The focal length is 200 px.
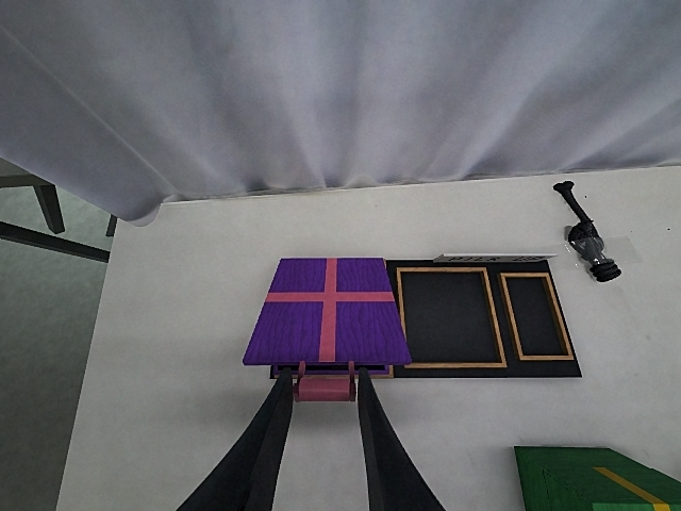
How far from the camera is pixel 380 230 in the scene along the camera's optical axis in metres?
0.254

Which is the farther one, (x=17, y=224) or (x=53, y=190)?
(x=17, y=224)

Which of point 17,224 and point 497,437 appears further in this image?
point 17,224

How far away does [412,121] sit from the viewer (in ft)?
0.622

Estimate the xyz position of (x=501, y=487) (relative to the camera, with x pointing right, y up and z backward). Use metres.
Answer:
(0.145, -0.208, -0.184)

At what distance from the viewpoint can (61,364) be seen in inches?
34.82

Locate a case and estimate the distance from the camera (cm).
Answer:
(356,330), 14.2 cm

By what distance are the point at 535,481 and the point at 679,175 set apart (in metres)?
0.435

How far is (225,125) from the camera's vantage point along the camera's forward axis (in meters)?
0.190

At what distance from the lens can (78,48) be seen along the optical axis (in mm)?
123

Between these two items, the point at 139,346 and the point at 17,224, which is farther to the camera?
the point at 17,224

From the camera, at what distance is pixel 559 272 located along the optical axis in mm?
240

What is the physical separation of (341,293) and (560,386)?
9.69 inches

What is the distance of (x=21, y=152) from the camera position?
5.69 inches

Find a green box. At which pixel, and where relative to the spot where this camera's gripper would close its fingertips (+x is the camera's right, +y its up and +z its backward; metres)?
(592, 458), offset (0.226, -0.104, -0.061)

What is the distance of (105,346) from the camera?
216 millimetres

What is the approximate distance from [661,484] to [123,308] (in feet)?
1.614

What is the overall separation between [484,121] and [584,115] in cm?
10.0

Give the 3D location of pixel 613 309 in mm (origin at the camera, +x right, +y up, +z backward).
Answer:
(304, -60, -228)
